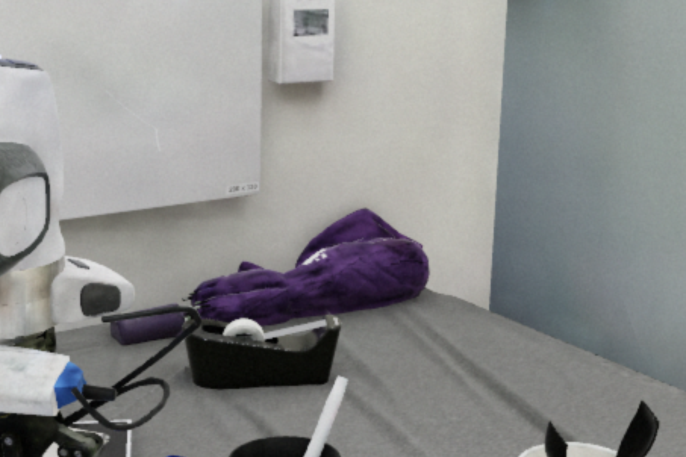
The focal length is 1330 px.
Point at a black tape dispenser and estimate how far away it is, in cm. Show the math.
Location: (317, 351)
Opposite edges: (187, 355), (336, 350)
Size in pixels = √((336 − 187)² + (355 − 350)²) = 149 px
Physical size ≈ 15.0 cm
Distance from the camera = focal length × physical size ÷ size in pixels = 1330 × 15.0 ÷ 149 = 133.9 cm
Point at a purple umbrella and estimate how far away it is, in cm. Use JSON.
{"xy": [338, 254], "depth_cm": 161.4}
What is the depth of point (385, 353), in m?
1.50
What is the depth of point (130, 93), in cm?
145.6
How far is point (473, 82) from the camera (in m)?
1.83
